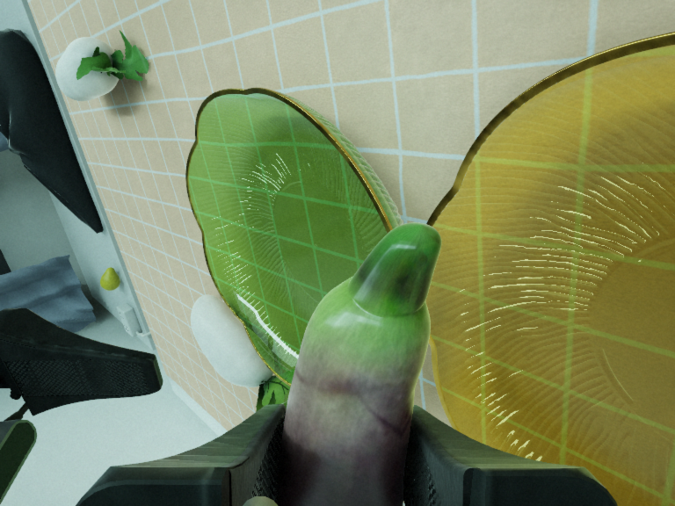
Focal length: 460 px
Operator: Quick one: depth of the purple eggplant near (343, 452)? (in inches) No need to be exact.
Robot: The camera sees the purple eggplant near (343, 452) at a depth of 4 inches.
Operator: From the camera's point of view, is the power strip near (133, 323) or the white radish near (91, 58) farther away?
Robot: Ranking the white radish near (91, 58) and the power strip near (133, 323) by depth, the farther comes out as the power strip.
Operator: Which of the spot at (606, 18) and the spot at (359, 70) is at the greater distance from the camera?
Robot: Seen from the camera, of the spot at (606, 18) and the spot at (359, 70) the further one is the spot at (359, 70).
